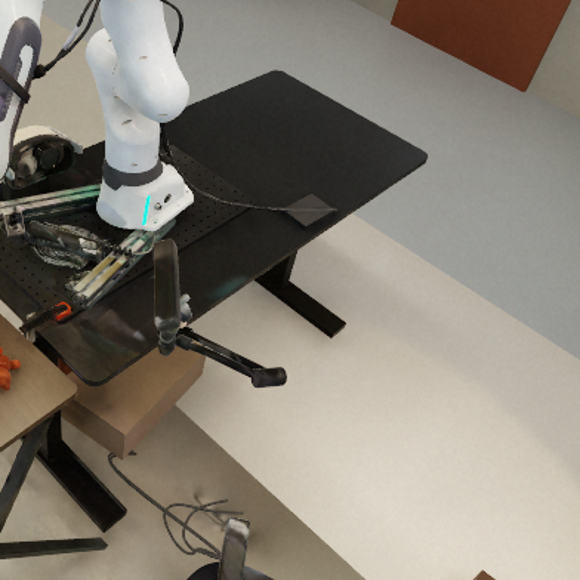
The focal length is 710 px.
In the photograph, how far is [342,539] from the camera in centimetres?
199.3

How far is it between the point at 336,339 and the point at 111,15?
5.102ft

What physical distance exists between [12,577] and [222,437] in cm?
68.9

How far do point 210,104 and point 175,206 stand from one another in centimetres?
57.5

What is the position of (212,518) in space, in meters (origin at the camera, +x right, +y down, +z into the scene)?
(-0.215, 0.613, 1.937)

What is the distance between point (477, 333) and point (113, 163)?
1697 millimetres

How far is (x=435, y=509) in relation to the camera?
2.132 m

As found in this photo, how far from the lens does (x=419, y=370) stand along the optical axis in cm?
249.6

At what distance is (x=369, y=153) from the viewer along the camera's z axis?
1998mm

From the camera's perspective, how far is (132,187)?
143.8 centimetres

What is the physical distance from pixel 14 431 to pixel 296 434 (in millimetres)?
1135

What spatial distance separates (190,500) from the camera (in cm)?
195.5

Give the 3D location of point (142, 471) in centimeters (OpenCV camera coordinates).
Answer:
(-41.6, 50.5, 197.9)

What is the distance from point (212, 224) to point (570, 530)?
55.23 inches

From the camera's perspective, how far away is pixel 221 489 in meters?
2.004

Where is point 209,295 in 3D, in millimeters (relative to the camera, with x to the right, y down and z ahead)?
(-173, 9, 1493)

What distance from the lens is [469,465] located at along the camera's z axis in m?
2.271

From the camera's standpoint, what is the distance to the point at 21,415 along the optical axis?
1211mm
